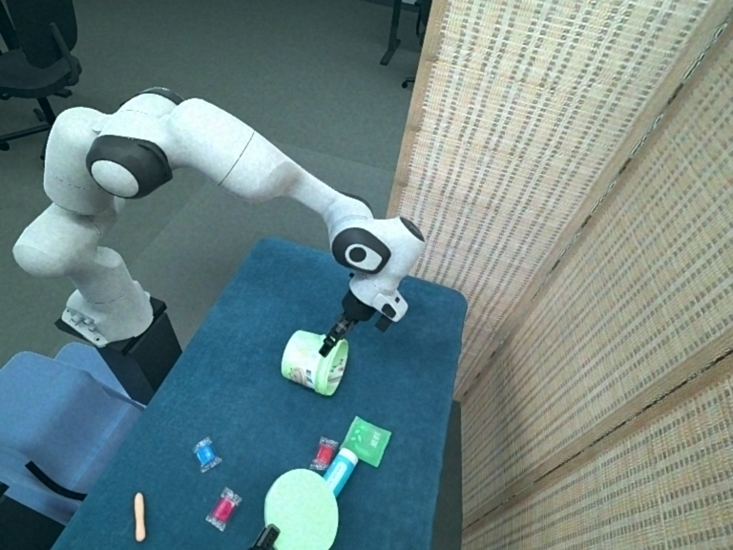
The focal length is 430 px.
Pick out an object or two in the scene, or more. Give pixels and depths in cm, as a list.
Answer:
- blue wrapped block [205, 453]: 94.4 cm
- green flat packet [366, 439]: 100.9 cm
- pink wrapped block [225, 510]: 87.6 cm
- red wrapped block [329, 449]: 97.9 cm

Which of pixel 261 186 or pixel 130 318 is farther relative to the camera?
pixel 130 318

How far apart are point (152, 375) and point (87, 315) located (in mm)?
274

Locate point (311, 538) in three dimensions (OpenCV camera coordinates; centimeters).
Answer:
(-9.3, 44.3, 71.8)

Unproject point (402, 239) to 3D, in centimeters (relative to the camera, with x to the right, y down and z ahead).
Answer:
(6.7, -6.7, 79.3)

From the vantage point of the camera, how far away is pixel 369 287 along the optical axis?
0.84m

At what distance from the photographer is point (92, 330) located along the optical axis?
3.481 ft

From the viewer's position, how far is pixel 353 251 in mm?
775

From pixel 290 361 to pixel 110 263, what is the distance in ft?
1.50

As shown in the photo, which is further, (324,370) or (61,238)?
(324,370)

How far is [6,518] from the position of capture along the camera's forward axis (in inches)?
34.58

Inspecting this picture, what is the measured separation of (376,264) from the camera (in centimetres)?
79.5

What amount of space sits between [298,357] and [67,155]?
0.60 meters

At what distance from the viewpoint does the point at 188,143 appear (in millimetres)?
637

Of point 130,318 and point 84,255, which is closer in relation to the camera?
point 84,255

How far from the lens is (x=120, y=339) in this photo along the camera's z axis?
3.557ft

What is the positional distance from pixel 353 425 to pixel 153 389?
63.4 centimetres

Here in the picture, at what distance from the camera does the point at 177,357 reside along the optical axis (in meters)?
1.32
